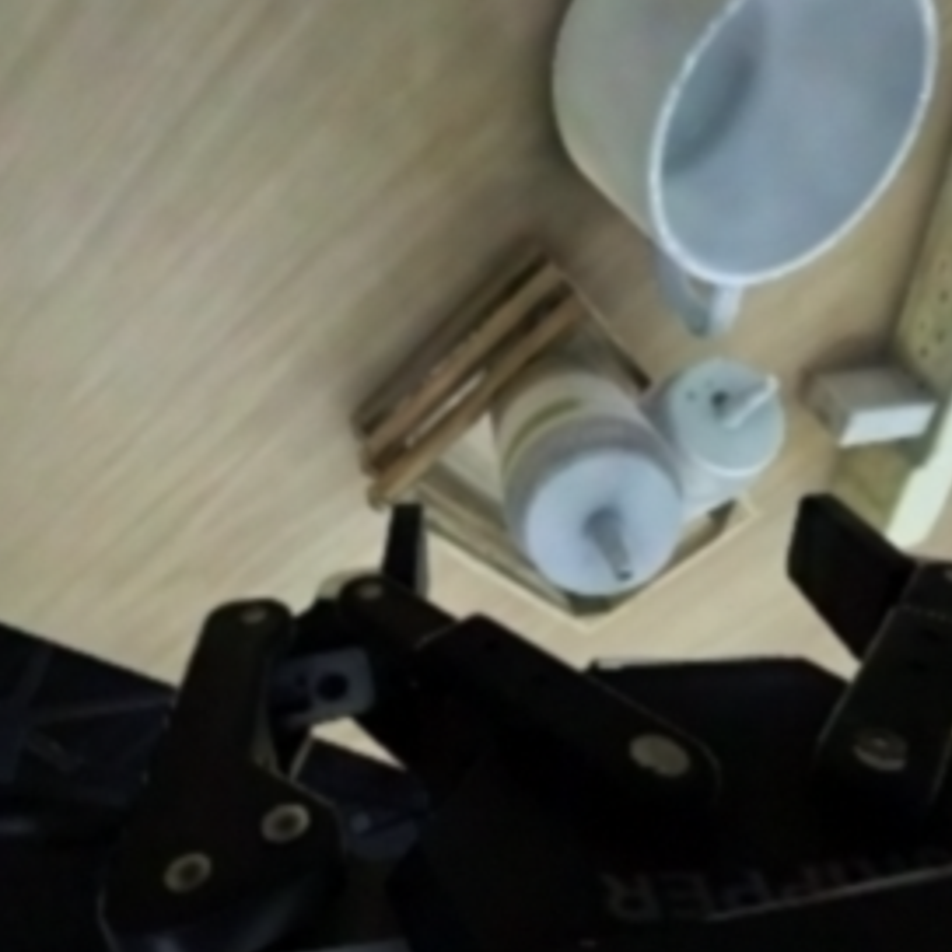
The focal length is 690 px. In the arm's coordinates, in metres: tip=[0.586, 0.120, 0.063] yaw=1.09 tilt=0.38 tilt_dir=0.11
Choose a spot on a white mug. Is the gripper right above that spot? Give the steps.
White mug: at (785, 64)
Going straight down, the gripper lands at: (533, 390)
Error right in the image ≈ 0.101 m
Error up in the image ≈ 0.066 m
Image right, in the arm's axes = (cos(yaw), sin(yaw)) = (cos(1.09), sin(1.09)) = (0.462, 0.887)
Image up, in the arm's axes = (-sin(yaw), cos(yaw)) = (-0.887, 0.462)
Move = error right · image right + error up · image up = 0.101 · (0.462, 0.887) + 0.066 · (-0.887, 0.462) = (-0.012, 0.120) m
New position = tip + move = (0.586, 0.120) + (-0.012, 0.120) = (0.574, 0.240) m
Distance to move = √((-0.012)² + 0.120²) = 0.121 m
Lined up (within 0.02 m)? 0.121 ≥ 0.02, so no
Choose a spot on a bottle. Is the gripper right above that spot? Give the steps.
Bottle: at (572, 393)
Going straight down, the gripper lands at: (533, 390)
Error right in the image ≈ 0.006 m
Error up in the image ≈ 0.010 m
Image right, in the arm's axes = (cos(yaw), sin(yaw)) = (cos(1.09), sin(1.09)) = (0.462, 0.887)
Image up, in the arm's axes = (-sin(yaw), cos(yaw)) = (-0.887, 0.462)
Move = error right · image right + error up · image up = 0.006 · (0.462, 0.887) + 0.010 · (-0.887, 0.462) = (-0.006, 0.010) m
New position = tip + move = (0.586, 0.120) + (-0.006, 0.010) = (0.580, 0.130) m
Distance to move = √((-0.006)² + 0.010²) = 0.012 m
Lined up (within 0.02 m)? 0.012 < 0.02, so yes
